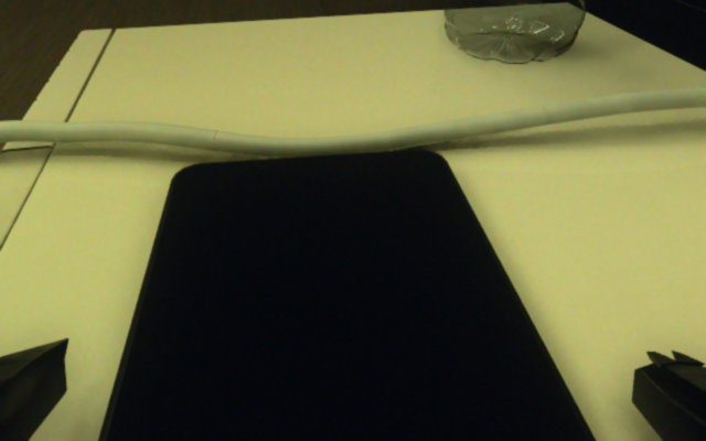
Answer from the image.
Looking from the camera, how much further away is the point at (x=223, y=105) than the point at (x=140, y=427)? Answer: 13 centimetres
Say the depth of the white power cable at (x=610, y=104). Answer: 19 centimetres
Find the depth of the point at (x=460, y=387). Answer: 10 centimetres
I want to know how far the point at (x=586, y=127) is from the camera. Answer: 20 centimetres
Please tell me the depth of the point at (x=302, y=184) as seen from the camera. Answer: 16 centimetres
